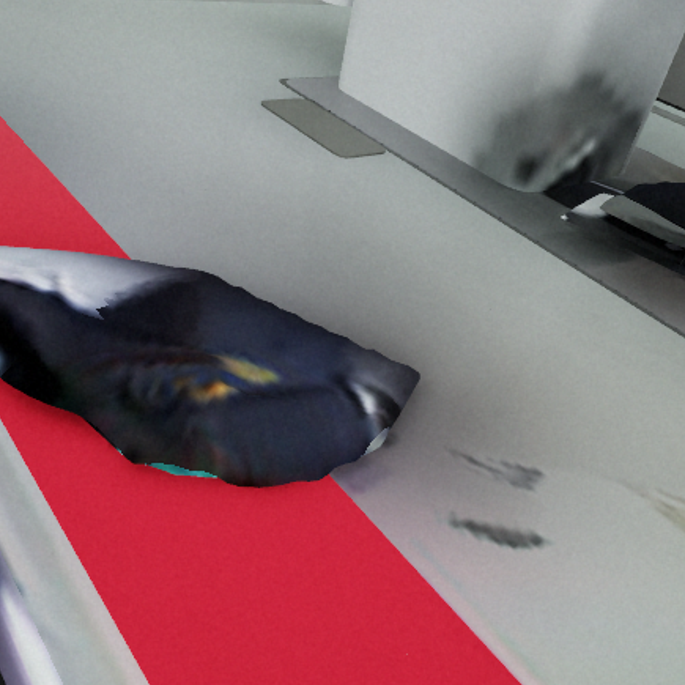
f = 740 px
Prompt: Quick one: point (x=441, y=556) nearer the lens than point (x=3, y=126)? Write 1 for yes and 0 for no.
Response: 1

Prompt: distance from camera to the navy fabric scrap near (x=205, y=397)? Tell me briefly.
Response: 18.4 centimeters from the camera.

Prompt: From where the camera is, is point (x=183, y=674) the more distant one compared to point (x=591, y=539)? Write 1 for yes and 0 for no.
Response: 0

Prompt: What's the z-distance of point (x=625, y=208) from the camera? Tell me briefly.
Response: Somewhere near 32.8 centimeters.

Prompt: i need the depth for point (x=443, y=666)
Tell me briefly.
Response: Roughly 14.8 centimeters from the viewpoint.

Prompt: Point (x=185, y=172) — depth? Tell me briefly.
Response: Approximately 31.0 centimeters.

Prompt: How far are the navy fabric scrap near (x=205, y=397) and point (x=185, y=172) from each other? Answer in a sentence.
Response: I get 15.5 centimeters.

Prompt: distance between point (x=443, y=666) and point (x=183, y=674)? Tell me briefly.
Response: 5.1 centimeters or so.

